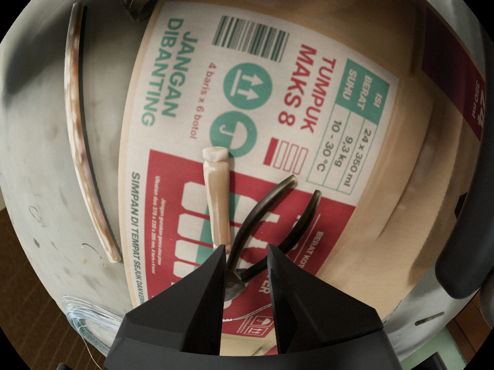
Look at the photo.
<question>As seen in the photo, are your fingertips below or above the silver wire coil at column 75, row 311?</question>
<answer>above</answer>
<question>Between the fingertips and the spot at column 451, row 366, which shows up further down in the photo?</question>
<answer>the spot at column 451, row 366</answer>
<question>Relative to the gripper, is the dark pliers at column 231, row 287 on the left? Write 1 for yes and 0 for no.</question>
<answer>1</answer>
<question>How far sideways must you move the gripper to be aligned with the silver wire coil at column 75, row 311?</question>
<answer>left 34.4 cm</answer>
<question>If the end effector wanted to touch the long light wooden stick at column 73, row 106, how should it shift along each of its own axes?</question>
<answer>left 14.3 cm; up 10.0 cm; forward 3.8 cm</answer>
